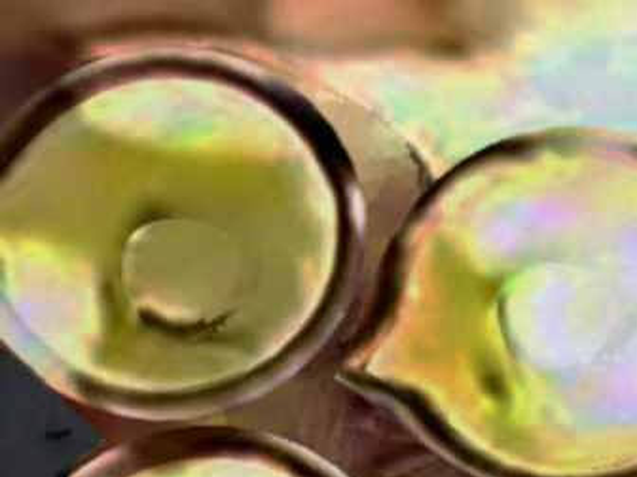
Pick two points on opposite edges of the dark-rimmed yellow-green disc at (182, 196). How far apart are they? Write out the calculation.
True size ≈ 6.9 cm
Edges: (182, 47), (182, 419)
Size in the image = 419 − 47 = 372 px
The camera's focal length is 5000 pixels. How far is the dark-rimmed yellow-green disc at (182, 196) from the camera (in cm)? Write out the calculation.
Distance = focal length × true size / size in the image = 5000 × 6.9 / 372 = 92.7 cm
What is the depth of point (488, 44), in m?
0.910
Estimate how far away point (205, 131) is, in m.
0.890
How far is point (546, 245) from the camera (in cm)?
88.5
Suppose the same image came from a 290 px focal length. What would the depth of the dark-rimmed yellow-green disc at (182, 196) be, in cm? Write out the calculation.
Distance = focal length × true size / size in the image = 290 × 6.9 / 372 = 5.4 cm
